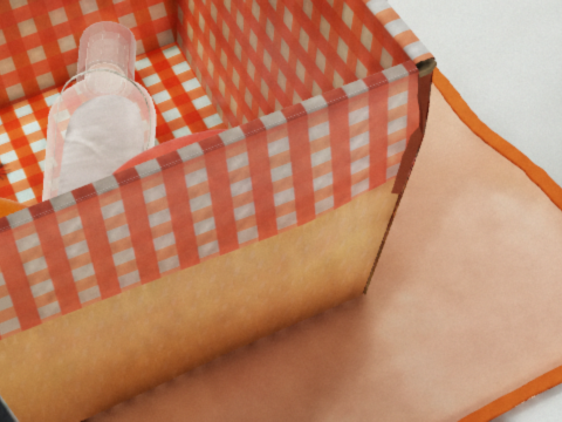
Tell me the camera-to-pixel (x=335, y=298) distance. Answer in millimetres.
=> 508
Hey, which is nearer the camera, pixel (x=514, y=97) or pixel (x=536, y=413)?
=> pixel (x=536, y=413)
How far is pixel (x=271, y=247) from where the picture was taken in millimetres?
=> 460
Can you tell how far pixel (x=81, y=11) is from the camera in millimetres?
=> 578
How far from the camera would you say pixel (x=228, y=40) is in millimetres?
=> 544
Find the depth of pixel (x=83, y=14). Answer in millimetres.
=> 579
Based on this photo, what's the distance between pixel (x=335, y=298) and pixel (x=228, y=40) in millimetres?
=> 90
